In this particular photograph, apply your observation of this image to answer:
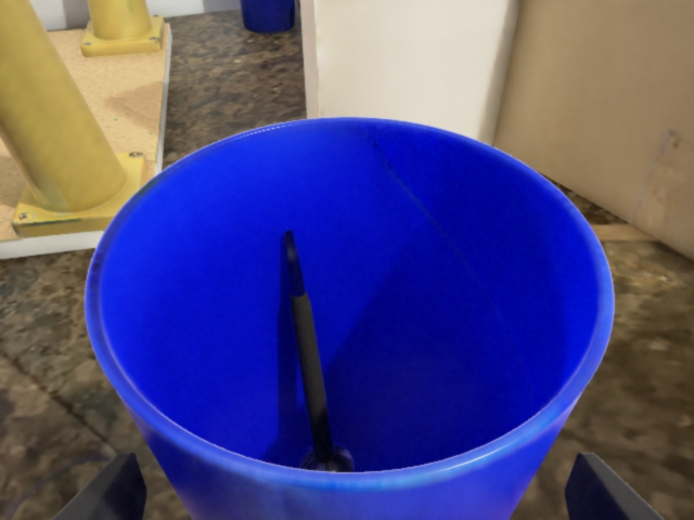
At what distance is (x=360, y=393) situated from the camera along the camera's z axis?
0.480ft

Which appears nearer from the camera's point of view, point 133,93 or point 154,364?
point 154,364

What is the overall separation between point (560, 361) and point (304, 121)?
55 mm

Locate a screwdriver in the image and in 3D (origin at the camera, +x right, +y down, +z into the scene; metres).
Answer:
(321,458), at (-0.006, 0.047, 0.136)

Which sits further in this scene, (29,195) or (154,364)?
(29,195)

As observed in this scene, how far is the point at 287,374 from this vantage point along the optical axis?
0.14 metres

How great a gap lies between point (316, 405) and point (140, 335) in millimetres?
55

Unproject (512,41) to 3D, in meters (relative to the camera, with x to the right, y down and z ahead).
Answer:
(0.097, -0.128, 0.336)

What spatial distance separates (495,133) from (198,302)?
31.5 cm

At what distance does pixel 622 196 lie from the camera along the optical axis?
31.9 cm

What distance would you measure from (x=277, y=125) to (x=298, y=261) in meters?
0.03

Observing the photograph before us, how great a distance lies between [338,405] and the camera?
0.15 metres

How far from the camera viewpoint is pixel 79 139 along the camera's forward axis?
268mm

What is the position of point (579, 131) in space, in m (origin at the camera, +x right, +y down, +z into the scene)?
(0.132, -0.073, 0.324)

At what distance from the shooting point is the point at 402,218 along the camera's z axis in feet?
0.35

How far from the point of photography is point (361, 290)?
12.2cm

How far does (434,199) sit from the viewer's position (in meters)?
0.10

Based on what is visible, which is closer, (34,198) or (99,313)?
(99,313)
